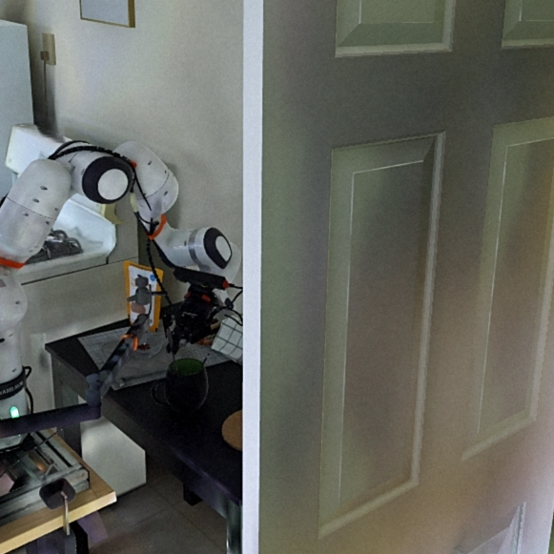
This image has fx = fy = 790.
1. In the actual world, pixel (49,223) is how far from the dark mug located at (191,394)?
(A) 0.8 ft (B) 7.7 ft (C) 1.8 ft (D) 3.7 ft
(C) 1.8 ft
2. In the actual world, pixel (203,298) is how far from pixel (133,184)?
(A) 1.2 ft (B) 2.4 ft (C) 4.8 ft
(A) 1.2 ft
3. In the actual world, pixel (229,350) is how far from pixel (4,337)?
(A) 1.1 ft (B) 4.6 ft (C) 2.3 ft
(C) 2.3 ft
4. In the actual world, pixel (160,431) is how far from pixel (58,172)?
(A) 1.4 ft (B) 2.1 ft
(B) 2.1 ft
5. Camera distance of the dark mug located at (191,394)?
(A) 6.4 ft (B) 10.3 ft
(A) 6.4 ft
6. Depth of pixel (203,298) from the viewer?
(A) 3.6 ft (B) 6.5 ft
(B) 6.5 ft
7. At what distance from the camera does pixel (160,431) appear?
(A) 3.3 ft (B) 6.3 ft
(B) 6.3 ft
